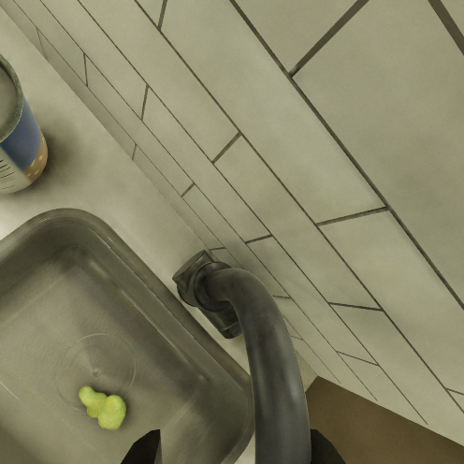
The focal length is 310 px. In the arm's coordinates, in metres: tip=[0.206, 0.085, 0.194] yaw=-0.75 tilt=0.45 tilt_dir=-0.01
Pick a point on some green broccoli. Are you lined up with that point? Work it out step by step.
Green broccoli: pixel (108, 406)
Going straight down, the gripper lands at: (158, 348)
Gap right in the picture ≈ -0.044 m
Gap up in the picture ≈ -0.038 m
Picture right, in the arm's axes = (cos(yaw), sin(yaw)) = (cos(-0.75), sin(-0.75)) = (0.732, -0.682)
Picture up, in the arm's axes = (-sin(yaw), cos(yaw)) = (0.682, 0.732)
Move = gap right * picture right + gap up * picture up = -0.044 * (0.732, -0.682) + (-0.038) * (0.682, 0.732) = (-0.058, 0.002) m
New position = tip + move = (0.206, 0.085) + (-0.058, 0.002) = (0.148, 0.087) m
Distance to move = sqrt((-0.058)^2 + 0.002^2) = 0.058 m
Lined up (within 0.02 m)? 0.058 >= 0.02, so no
